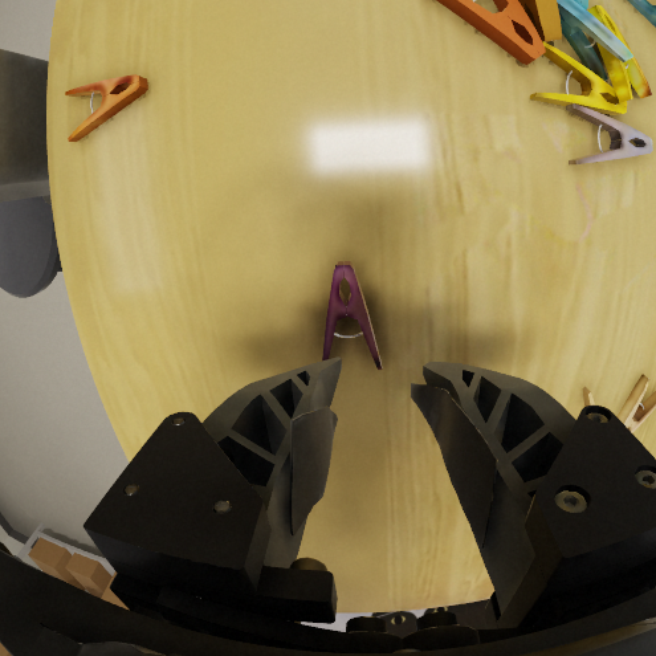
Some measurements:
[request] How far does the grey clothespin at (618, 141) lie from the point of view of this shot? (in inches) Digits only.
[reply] 4.8
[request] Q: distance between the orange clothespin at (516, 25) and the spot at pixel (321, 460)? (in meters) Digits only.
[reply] 0.187
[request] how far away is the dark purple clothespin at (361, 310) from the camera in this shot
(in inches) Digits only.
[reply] 6.5
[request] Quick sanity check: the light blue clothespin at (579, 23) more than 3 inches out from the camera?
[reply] Yes
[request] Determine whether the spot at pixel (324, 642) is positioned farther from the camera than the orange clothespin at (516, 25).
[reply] No
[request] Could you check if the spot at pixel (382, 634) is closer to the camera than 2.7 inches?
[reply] Yes
